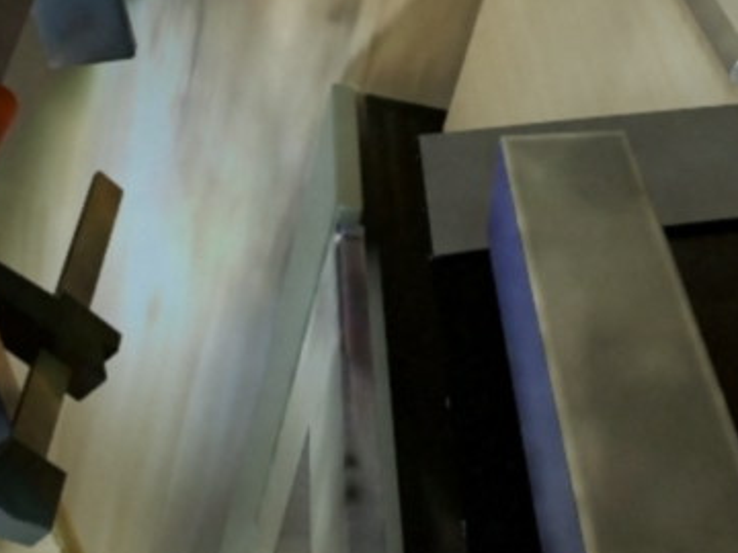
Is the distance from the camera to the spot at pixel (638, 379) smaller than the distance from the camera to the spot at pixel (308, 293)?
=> Yes
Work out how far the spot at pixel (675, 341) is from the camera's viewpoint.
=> ~0.197m
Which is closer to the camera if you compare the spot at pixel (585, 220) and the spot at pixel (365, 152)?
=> The spot at pixel (585, 220)
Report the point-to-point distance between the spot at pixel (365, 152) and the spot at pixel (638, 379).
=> ~1.036m
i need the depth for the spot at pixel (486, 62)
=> ~1.099m
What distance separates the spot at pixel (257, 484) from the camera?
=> ~1.317m
